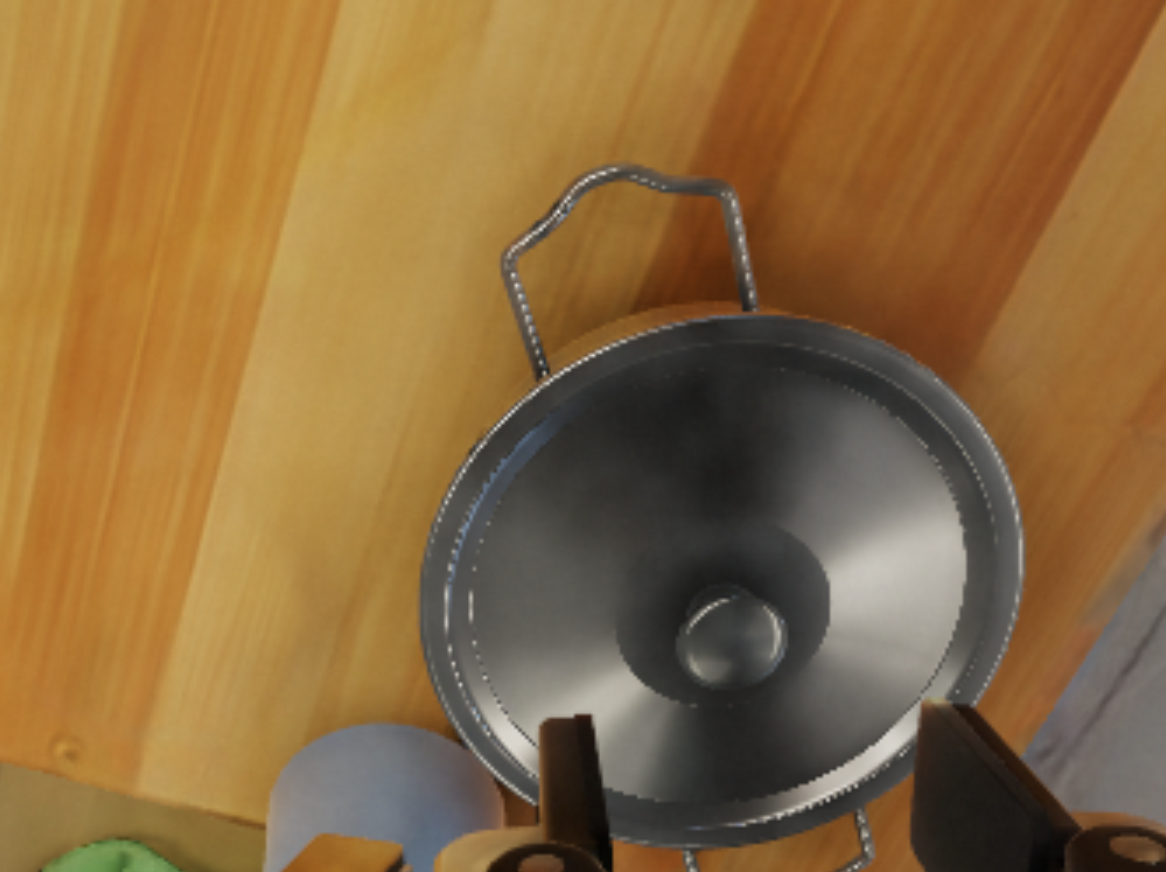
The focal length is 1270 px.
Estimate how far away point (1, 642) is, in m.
0.244
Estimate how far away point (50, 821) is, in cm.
36.5
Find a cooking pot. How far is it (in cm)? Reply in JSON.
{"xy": [667, 316], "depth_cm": 20.5}
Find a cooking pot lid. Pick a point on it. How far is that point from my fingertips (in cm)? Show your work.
Where the fingertips would meet: at (748, 769), depth ~ 17.1 cm
Cooking pot lid: at (649, 481), depth ~ 19.6 cm
Ahead = object depth - fingertip depth = 19.6 - 17.1 = 2.5 cm
Right of the fingertips ~ -1.1 cm
Down from the fingertips ~ -4.1 cm
Straight-line distance = sqrt(ahead**2 + right**2 + down**2) = sqrt(2.5**2 + (-1.1)**2 + (-4.1)**2) = 4.9 cm
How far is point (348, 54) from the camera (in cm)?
19.6
